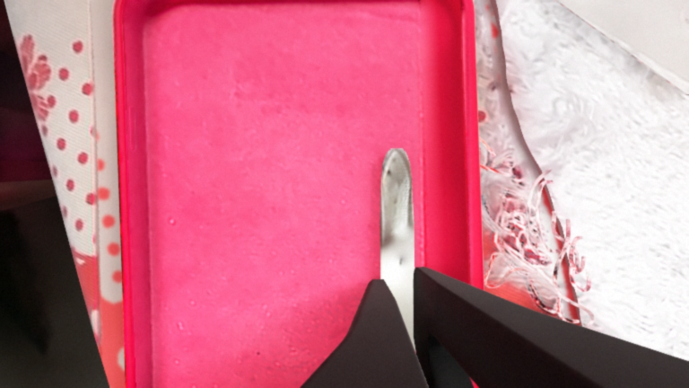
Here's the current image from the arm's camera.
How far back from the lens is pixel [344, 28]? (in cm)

roughly 7.7 cm

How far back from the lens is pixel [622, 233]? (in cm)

roughly 7.8 cm

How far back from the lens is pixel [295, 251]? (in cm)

roughly 7.8 cm

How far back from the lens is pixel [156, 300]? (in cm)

roughly 7.8 cm

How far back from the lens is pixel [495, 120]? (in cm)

roughly 8.1 cm

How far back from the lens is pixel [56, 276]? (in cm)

roughly 80.9 cm

